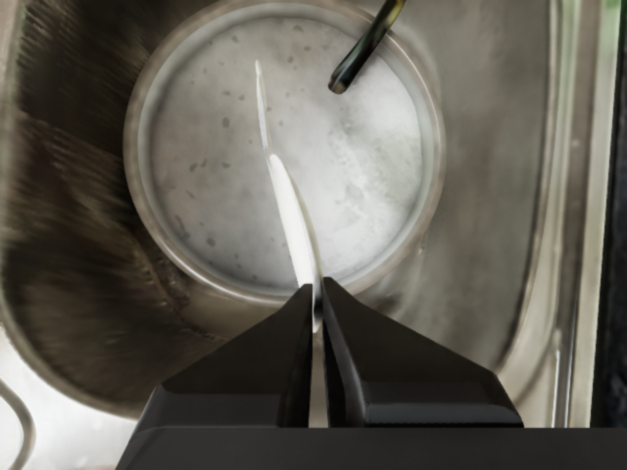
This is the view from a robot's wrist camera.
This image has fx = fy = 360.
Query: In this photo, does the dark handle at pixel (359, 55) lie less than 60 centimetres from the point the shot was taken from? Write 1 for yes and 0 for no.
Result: 1
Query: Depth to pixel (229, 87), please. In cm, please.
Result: 31.6 centimetres
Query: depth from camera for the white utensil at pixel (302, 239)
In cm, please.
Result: 14.9 centimetres
